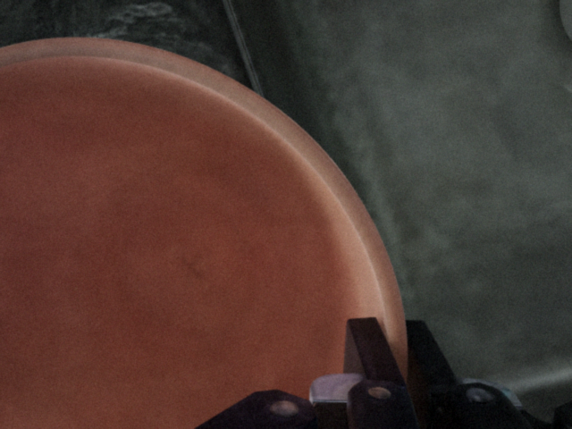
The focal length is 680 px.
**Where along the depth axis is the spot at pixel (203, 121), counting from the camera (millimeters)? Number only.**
200

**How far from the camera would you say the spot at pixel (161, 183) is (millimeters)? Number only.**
226

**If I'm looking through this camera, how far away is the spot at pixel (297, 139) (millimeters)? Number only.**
144

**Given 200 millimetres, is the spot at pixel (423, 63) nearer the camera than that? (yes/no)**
No

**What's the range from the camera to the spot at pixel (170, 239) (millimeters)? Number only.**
232

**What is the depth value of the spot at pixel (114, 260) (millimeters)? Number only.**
237

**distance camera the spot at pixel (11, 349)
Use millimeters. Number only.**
223

